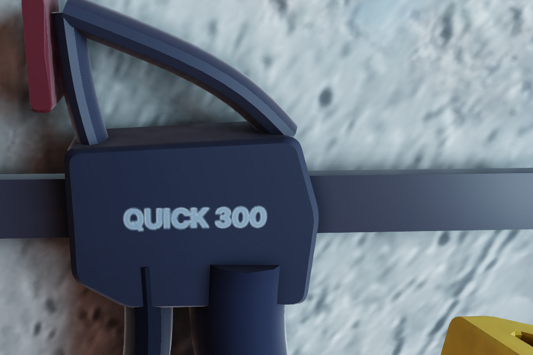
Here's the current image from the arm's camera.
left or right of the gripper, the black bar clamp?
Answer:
Right, as far as I can tell.
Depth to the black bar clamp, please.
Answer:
Looks like 168 millimeters.
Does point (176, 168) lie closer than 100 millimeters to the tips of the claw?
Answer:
Yes.
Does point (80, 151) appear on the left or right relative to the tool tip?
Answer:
Left, as far as I can tell.
